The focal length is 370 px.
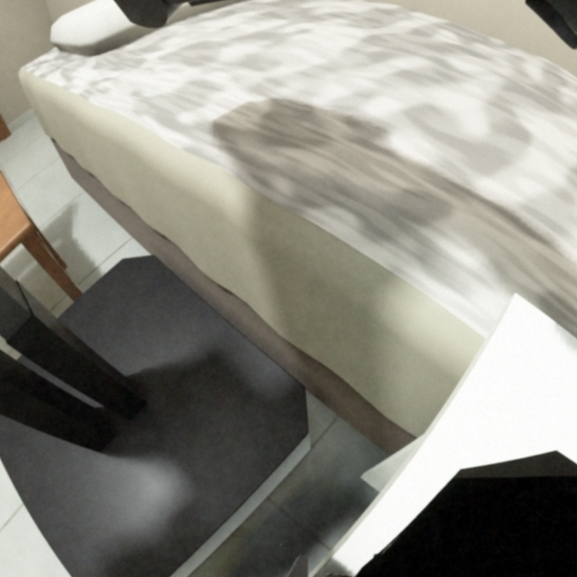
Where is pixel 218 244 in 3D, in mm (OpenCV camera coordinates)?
(-96, -61, 499)

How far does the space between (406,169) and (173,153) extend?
0.945 ft

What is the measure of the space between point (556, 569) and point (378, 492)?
87.7cm

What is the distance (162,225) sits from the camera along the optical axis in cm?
65.8

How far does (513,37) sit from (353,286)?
3.417 feet

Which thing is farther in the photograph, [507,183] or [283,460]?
[283,460]

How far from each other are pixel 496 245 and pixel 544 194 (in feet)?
0.444

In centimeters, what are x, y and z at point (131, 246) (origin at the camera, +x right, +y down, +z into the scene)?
(-54.3, -14.9, 119.8)

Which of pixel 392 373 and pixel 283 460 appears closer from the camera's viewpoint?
pixel 392 373

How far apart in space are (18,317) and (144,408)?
36.4cm

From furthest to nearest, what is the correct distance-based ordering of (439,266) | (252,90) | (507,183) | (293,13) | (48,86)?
1. (293,13)
2. (48,86)
3. (252,90)
4. (507,183)
5. (439,266)

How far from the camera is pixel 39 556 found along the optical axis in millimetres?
655

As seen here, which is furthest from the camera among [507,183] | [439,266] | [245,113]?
[245,113]

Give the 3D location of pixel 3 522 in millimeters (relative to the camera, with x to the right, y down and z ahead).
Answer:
(-851, 658, 697)

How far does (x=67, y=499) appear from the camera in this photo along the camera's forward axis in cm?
54.7

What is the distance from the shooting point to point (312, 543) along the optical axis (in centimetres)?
68.8

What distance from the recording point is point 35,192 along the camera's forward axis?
1.461 meters

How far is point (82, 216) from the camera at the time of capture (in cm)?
131.6

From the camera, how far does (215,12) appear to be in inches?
32.74

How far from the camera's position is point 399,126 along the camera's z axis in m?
0.434

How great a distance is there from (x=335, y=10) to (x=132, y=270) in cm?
83.9

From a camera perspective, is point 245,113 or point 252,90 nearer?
point 245,113

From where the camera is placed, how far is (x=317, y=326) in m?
0.443
